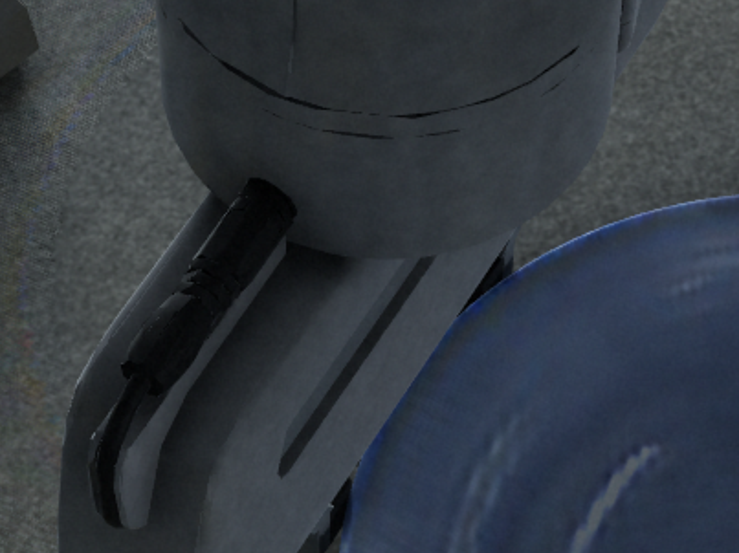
<question>From this vantage point, how far off is the point at (675, 420)?</question>
<answer>about 79.2 cm</answer>
<question>At what distance from the camera does the point at (686, 455) appear?</question>
<answer>about 78.8 cm</answer>
<question>How far away from the viewer does the point at (120, 15) sit?</question>
<answer>about 86.7 cm</answer>
<question>At what distance from the camera does the point at (662, 339) appear?</question>
<answer>about 79.6 cm</answer>
<question>Range to the point at (402, 30)?</question>
<answer>about 60.9 cm</answer>
